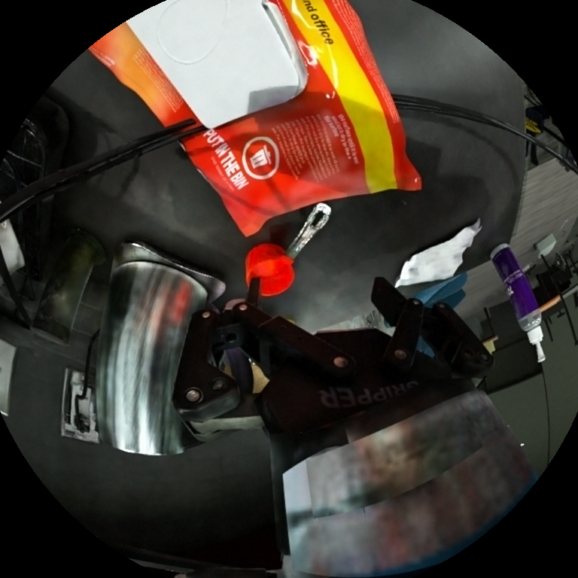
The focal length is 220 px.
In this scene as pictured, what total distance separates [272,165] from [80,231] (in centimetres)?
25.7

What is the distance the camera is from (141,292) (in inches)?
7.91

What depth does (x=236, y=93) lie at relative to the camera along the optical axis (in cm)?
6.7

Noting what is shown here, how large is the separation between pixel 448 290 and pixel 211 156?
1820 mm

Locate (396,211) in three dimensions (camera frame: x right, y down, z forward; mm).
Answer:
(117, -84, 205)

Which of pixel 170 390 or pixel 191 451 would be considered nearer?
pixel 170 390

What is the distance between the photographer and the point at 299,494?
30mm

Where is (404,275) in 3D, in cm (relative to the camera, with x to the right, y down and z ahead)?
(17.9, -2.2, 30.2)

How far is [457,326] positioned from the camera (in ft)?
0.302

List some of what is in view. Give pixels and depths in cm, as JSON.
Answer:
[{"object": "white tissue", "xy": [413, 272], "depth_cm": 29.9}, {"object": "dark green cylinder", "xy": [53, 309], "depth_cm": 13.4}, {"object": "purple pump bottle", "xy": [524, 291], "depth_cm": 19.7}, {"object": "red measuring cup", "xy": [280, 270], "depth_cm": 27.1}]

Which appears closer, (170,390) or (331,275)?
(170,390)

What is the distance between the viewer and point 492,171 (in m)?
0.138

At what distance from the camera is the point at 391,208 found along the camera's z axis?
7.91 inches

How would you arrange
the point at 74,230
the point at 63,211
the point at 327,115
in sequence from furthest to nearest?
the point at 74,230
the point at 63,211
the point at 327,115

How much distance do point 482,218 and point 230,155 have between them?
0.314m

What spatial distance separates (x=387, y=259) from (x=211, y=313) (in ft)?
0.844

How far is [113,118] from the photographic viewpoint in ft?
0.294

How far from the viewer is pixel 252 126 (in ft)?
0.303
